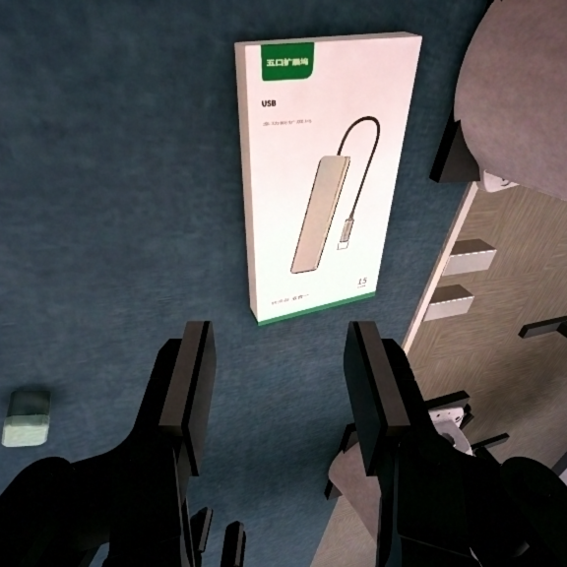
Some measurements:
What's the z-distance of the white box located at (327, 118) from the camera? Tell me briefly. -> The white box located at (327, 118) is at a depth of 24 centimetres.
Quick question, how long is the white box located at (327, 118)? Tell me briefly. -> End to end, the white box located at (327, 118) spans about 20 centimetres.
